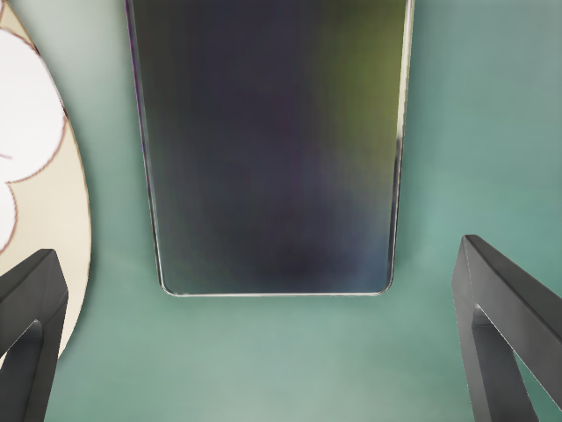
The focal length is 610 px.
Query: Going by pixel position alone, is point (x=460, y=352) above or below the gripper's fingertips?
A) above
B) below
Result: B) below
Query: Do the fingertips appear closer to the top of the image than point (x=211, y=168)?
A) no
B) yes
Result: A) no
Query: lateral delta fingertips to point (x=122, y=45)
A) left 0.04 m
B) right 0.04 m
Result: A) left 0.04 m
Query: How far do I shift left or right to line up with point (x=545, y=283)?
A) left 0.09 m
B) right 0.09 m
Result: B) right 0.09 m
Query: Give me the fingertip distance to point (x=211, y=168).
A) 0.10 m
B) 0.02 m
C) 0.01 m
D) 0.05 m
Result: D) 0.05 m
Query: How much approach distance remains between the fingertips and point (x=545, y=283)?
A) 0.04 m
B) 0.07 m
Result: A) 0.04 m
